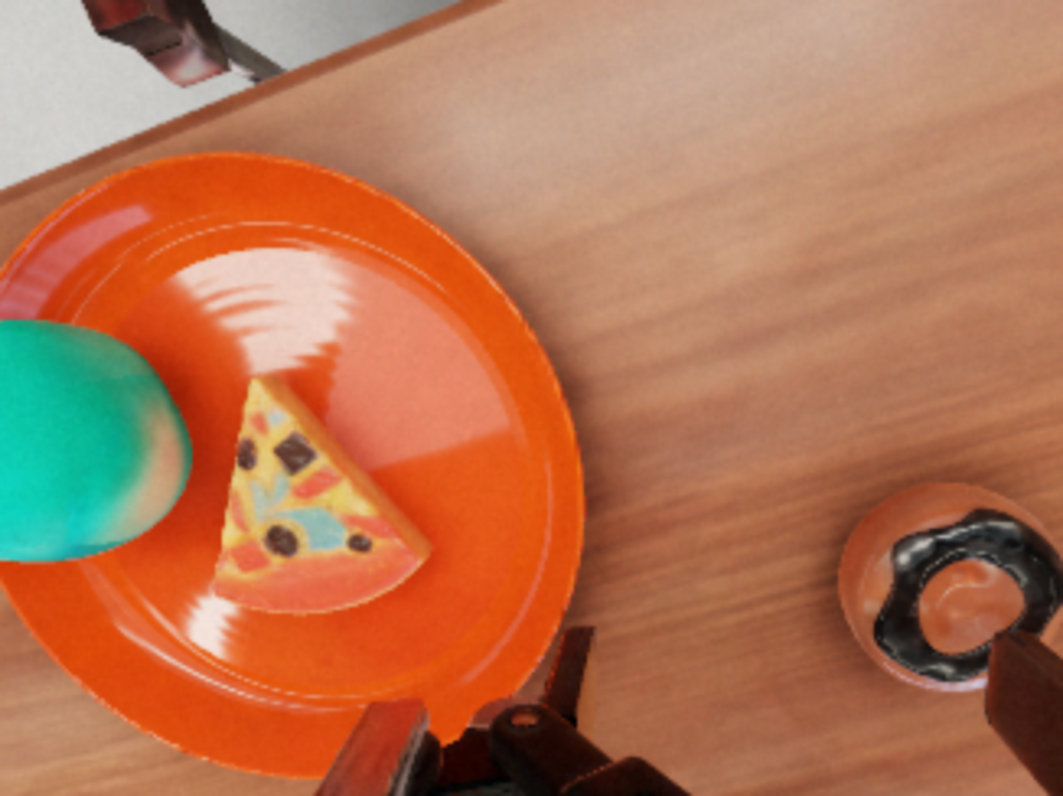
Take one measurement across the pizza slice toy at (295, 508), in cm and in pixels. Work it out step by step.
Real span ≈ 5.7 cm
Opposite edges: (212, 585), (351, 459)
Span in the image = √((351 − 212)² + (585 − 459)²) = 188 px
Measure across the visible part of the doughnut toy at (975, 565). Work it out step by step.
Real span ≈ 5.7 cm
Opposite edges: (861, 642), (1039, 523)
Span in the image = √((1039 − 861)² + (642 − 523)²) = 214 px
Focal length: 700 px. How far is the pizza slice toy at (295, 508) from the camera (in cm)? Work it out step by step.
Depth = focal length × real span ÷ span in the image = 700 × 5.7 ÷ 188 = 21.2 cm
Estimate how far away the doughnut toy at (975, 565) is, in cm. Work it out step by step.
Depth = focal length × real span ÷ span in the image = 700 × 5.7 ÷ 214 = 18.6 cm
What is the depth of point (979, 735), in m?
0.23
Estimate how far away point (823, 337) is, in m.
0.20
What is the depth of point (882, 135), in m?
0.19
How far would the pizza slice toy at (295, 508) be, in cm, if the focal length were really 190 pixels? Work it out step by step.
Depth = focal length × real span ÷ span in the image = 190 × 5.7 ÷ 188 = 5.8 cm
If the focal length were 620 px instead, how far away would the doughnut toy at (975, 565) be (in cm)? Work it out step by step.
Depth = focal length × real span ÷ span in the image = 620 × 5.7 ÷ 214 = 16.5 cm
